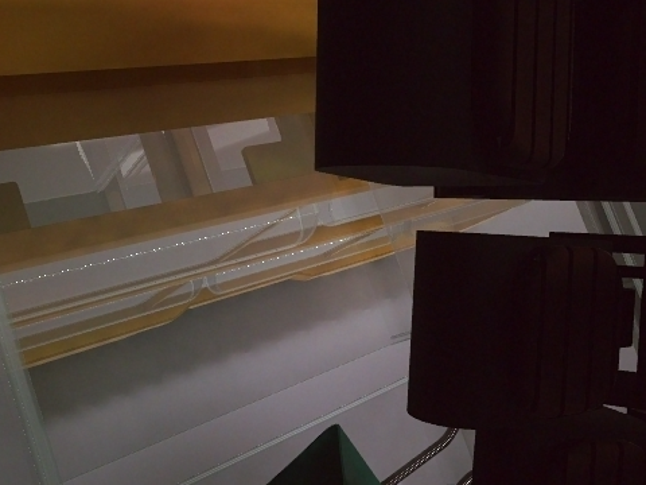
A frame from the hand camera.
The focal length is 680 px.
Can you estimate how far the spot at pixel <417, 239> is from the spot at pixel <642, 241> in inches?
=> 1.2
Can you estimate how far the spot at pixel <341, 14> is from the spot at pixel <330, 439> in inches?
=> 3.2
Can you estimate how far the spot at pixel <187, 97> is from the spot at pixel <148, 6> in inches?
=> 0.4
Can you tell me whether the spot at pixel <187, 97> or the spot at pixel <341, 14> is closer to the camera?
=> spot at pixel <341, 14>
